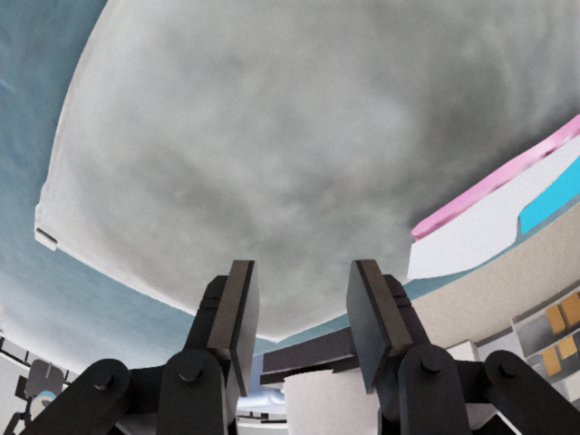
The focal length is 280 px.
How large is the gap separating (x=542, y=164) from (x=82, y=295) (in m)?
0.313

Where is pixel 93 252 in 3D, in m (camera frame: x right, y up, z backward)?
(-0.103, -0.018, -0.123)

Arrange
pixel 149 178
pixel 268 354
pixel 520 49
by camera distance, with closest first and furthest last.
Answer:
pixel 520 49 → pixel 149 178 → pixel 268 354

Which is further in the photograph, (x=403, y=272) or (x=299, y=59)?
(x=403, y=272)

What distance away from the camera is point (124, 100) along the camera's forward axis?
65 millimetres

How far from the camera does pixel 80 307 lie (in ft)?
0.725

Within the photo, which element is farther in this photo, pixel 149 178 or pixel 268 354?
pixel 268 354

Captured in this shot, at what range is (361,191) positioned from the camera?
8.9cm

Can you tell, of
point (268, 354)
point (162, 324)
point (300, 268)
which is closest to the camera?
point (300, 268)

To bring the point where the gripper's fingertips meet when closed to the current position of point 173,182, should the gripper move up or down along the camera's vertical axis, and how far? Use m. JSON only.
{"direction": "up", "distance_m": 0.036}

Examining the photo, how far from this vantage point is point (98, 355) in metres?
0.380

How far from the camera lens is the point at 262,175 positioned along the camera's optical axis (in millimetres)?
85

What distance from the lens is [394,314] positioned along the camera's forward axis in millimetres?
63

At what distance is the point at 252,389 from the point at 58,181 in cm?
53.6

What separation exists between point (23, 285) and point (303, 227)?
320mm

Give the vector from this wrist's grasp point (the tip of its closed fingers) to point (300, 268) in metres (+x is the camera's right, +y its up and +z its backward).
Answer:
(0.000, 0.002, -0.033)

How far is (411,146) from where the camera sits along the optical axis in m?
0.076

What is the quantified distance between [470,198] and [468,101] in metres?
0.035

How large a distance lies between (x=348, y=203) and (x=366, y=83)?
0.135ft

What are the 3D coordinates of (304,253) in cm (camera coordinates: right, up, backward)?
(0.6, -1.4, -11.2)

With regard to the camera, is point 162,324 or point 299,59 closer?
point 299,59

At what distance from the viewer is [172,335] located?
249 millimetres

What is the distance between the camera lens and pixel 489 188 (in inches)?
3.14

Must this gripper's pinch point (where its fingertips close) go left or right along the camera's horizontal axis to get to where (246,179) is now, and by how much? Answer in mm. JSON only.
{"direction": "left", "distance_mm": 18}

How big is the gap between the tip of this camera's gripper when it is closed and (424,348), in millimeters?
43

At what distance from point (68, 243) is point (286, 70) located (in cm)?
14.6

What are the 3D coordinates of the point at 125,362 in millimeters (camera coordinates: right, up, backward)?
(-279, -245, -380)
